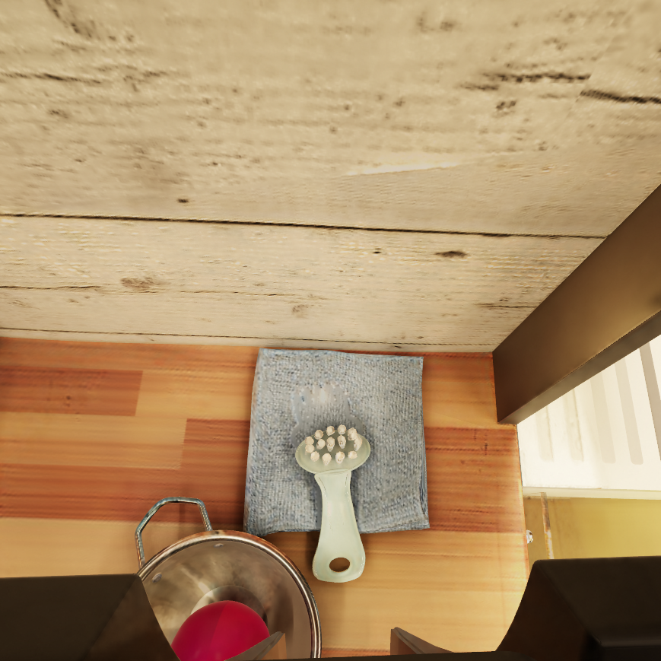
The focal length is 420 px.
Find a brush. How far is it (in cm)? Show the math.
Location: (341, 538)
Edges: (326, 580), (333, 429)
Span in the image = sqrt((333 - 326)**2 + (580 - 429)**2) = 151 px
Actual span ~ 8.0 cm
Distance = focal length * actual span / span in the image = 420 * 8.0 / 151 = 22.3 cm
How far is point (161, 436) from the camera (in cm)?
24.8
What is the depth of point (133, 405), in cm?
25.3
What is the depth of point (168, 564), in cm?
20.9
